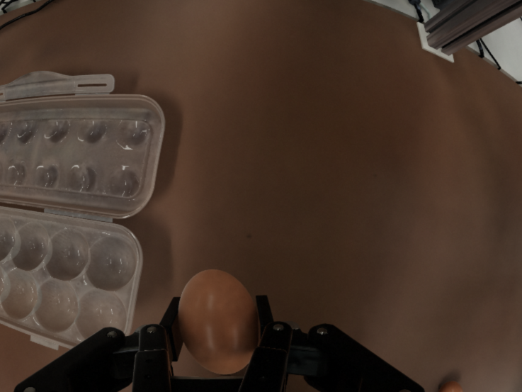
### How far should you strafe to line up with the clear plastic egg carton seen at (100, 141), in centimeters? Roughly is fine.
12 centimeters to the left

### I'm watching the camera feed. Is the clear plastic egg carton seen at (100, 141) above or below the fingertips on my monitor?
above

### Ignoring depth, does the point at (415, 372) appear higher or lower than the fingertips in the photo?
lower

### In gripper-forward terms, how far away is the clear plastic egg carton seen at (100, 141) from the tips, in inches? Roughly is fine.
4 inches

